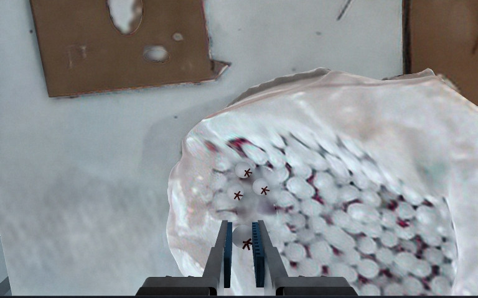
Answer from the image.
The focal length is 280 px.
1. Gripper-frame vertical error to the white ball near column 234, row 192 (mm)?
You'd move 13 mm up.
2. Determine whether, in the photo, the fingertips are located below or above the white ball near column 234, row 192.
In the photo, the fingertips are below the white ball near column 234, row 192.
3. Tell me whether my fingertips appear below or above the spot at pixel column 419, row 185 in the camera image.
In the camera image, the fingertips are below the spot at pixel column 419, row 185.
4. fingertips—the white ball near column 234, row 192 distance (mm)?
55 mm from the fingertips.
